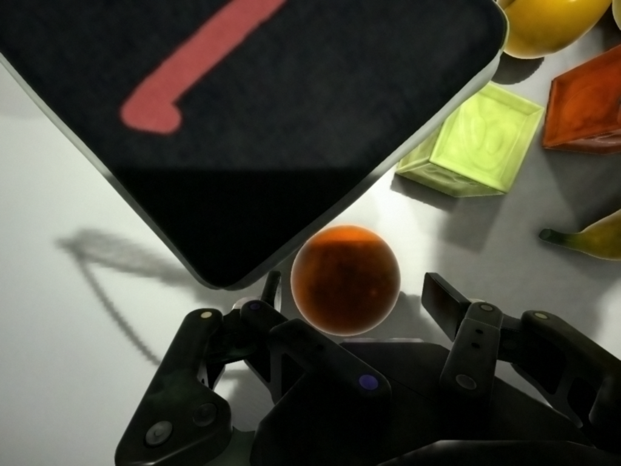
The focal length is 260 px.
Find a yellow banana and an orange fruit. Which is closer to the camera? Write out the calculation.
Yellow banana: at (606, 238), depth ~ 19.2 cm
Orange fruit: at (360, 289), depth ~ 14.2 cm
Depths: 14.2 < 19.2
Answer: orange fruit
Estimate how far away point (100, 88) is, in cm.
4.5
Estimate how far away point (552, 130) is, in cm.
20.4
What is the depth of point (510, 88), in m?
0.20
